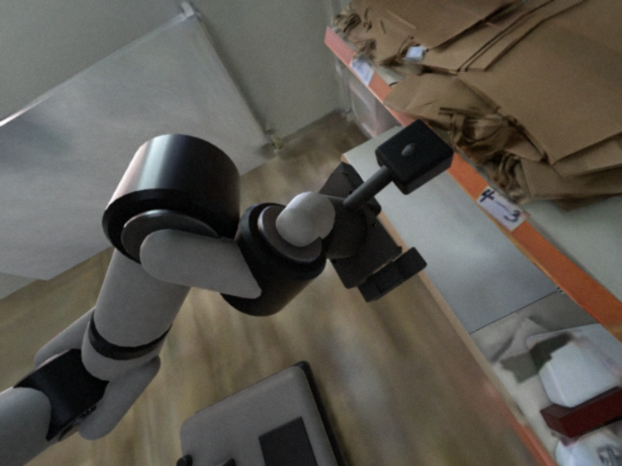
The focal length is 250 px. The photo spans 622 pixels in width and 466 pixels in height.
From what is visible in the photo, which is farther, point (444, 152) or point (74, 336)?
point (74, 336)

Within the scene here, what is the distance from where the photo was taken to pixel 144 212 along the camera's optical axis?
11.2 centimetres

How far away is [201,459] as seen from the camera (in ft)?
2.57

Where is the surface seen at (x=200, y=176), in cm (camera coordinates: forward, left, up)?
(12.4, 5.5, 2.8)

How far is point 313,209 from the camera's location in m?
0.15

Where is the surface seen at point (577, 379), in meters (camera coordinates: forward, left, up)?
(0.659, -0.705, -0.390)

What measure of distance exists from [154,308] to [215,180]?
0.11m

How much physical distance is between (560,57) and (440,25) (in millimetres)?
228

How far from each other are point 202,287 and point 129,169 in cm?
7.1

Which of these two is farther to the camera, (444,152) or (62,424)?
(62,424)

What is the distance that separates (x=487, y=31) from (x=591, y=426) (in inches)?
36.87

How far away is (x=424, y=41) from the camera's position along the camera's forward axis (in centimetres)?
51.7

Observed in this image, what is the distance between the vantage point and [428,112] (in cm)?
46.2

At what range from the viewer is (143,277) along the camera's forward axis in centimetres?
15.1

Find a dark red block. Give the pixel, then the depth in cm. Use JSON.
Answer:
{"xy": [607, 409], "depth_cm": 61.5}

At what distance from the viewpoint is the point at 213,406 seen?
0.85m

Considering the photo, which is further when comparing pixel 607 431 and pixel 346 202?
pixel 607 431

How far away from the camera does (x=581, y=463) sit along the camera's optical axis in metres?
0.61
